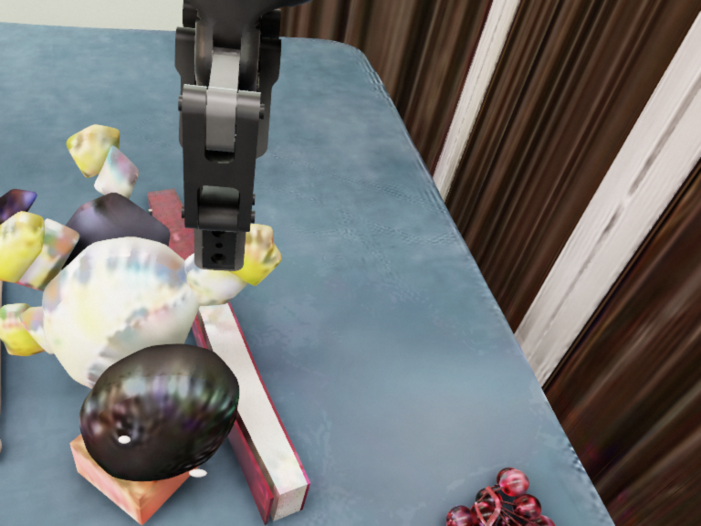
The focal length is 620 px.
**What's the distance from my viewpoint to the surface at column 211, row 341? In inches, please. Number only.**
18.1

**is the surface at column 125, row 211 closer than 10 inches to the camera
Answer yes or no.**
No.

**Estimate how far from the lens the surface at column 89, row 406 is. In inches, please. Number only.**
13.0

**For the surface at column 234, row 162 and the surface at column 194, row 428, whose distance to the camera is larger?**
surface at column 194, row 428

